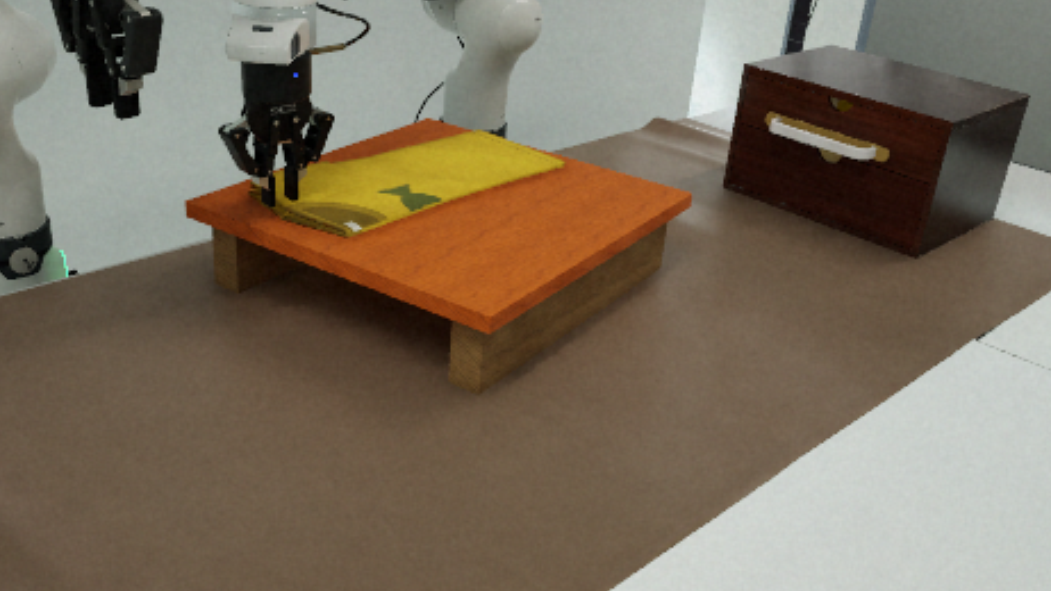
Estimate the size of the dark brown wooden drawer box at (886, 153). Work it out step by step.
Actual span ≈ 42.4 cm
Edge pixels: (734, 114), (1002, 184)
Apparent span = √((1002 − 734)² + (184 − 114)²) = 277 px
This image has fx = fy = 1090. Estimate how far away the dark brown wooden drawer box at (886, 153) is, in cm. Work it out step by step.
Distance from the camera = focal length × actual span / apparent span = 1090 × 42.4 / 277 = 166.8 cm
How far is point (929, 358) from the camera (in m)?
1.28
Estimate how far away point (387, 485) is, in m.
1.00
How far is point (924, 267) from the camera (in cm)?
154.2
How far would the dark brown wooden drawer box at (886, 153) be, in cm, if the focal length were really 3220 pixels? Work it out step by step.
Distance from the camera = focal length × actual span / apparent span = 3220 × 42.4 / 277 = 492.9 cm
